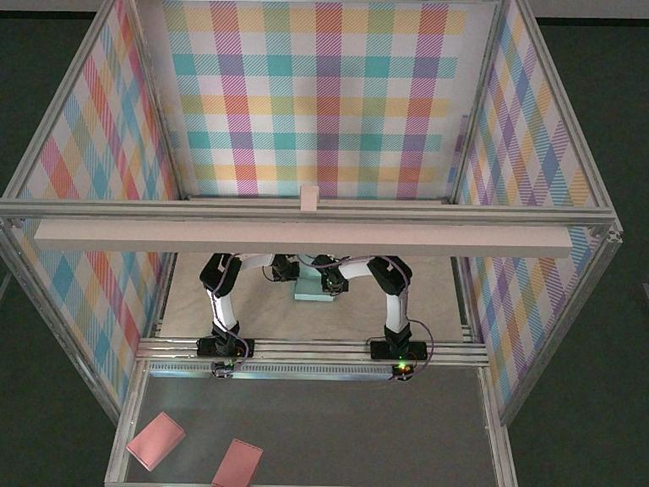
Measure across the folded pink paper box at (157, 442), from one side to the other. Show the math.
True span ≈ 11.0 cm
Edge pixels: (144, 428), (168, 453)
Apparent span = √((168 - 144)² + (453 - 428)²) = 35 px
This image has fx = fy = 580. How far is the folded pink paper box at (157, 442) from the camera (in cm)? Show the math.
Distance = focal length · true span / apparent span = 580 · 11.0 / 35 = 182.3 cm
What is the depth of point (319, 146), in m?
2.387
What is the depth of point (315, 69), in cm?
211.2
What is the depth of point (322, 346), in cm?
209.9
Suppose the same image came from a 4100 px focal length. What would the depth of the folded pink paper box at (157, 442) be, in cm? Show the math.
Distance = focal length · true span / apparent span = 4100 · 11.0 / 35 = 1288.6 cm
